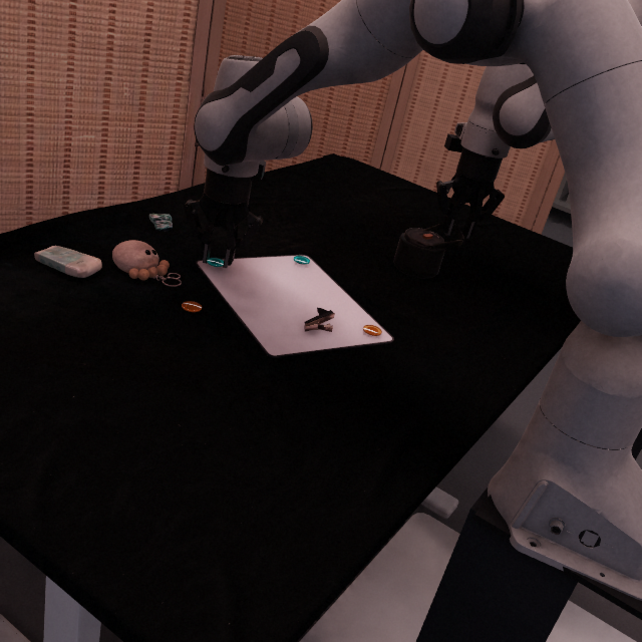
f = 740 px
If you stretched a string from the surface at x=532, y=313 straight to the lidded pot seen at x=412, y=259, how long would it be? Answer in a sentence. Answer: The 3D distance between the surface at x=532, y=313 and the lidded pot seen at x=412, y=259 comes to 0.25 meters.
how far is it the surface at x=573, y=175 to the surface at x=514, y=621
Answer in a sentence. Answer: The distance separating the surface at x=573, y=175 and the surface at x=514, y=621 is roughly 0.54 meters.
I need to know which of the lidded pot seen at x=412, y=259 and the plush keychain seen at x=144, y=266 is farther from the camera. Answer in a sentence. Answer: Between the lidded pot seen at x=412, y=259 and the plush keychain seen at x=144, y=266, the greater distance from the camera belongs to the lidded pot.
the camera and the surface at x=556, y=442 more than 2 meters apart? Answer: Nope.
